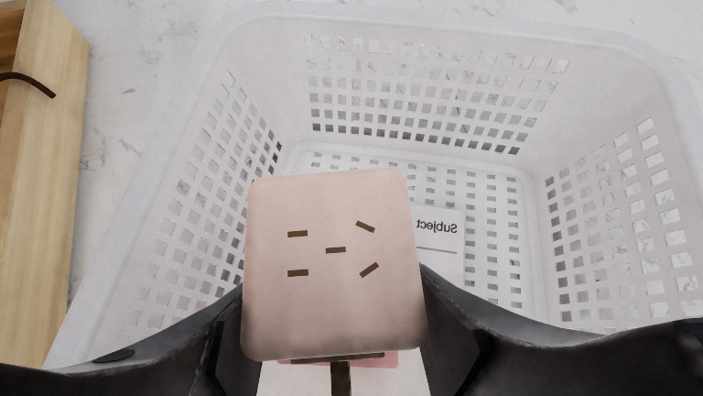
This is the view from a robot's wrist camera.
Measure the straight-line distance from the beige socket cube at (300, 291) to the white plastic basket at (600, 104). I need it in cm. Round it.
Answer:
22
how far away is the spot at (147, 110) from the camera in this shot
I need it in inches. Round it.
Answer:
12
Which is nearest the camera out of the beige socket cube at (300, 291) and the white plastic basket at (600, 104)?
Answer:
beige socket cube
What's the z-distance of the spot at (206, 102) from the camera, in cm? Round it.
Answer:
18
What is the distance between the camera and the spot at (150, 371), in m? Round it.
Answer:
0.06
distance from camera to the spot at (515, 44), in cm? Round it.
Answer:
20
